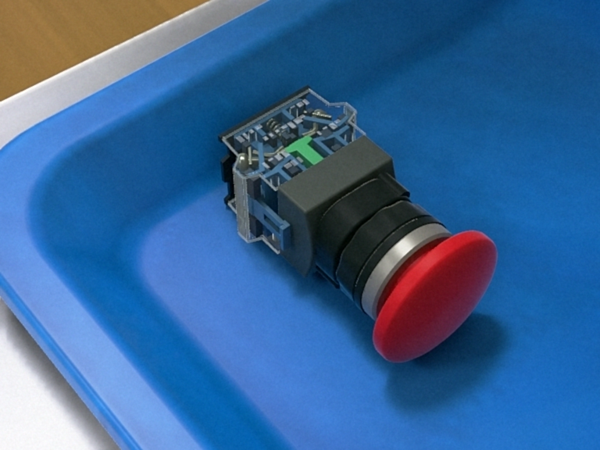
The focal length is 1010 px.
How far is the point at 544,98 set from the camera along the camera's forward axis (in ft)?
1.033

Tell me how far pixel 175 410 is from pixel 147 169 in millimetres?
81

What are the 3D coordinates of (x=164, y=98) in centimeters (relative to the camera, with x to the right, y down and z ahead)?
(-3.7, -3.5, 27.7)

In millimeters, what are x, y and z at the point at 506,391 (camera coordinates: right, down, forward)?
(52, 42, 254)

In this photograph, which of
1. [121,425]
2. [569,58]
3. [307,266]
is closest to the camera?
[121,425]

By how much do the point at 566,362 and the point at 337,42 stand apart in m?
0.116

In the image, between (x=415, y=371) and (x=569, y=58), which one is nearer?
(x=415, y=371)

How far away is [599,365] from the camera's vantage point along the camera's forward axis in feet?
0.851

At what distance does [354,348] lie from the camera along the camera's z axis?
0.851ft

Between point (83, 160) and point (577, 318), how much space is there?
137 millimetres

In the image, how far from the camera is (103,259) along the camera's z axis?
26.4 cm

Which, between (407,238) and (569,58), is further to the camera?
(569,58)

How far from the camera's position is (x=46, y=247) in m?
0.246

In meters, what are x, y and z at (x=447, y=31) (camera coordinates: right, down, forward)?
(0.048, -0.063, 0.328)

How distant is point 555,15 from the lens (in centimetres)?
33.8

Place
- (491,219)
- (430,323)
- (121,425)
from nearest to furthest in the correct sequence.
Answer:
(121,425)
(430,323)
(491,219)

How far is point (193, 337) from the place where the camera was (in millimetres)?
259

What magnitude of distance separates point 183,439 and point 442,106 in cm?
14.3

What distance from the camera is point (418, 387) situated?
0.831 ft

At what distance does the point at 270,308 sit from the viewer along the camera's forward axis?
0.265 m

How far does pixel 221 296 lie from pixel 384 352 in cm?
5.0

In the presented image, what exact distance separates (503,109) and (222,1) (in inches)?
3.98
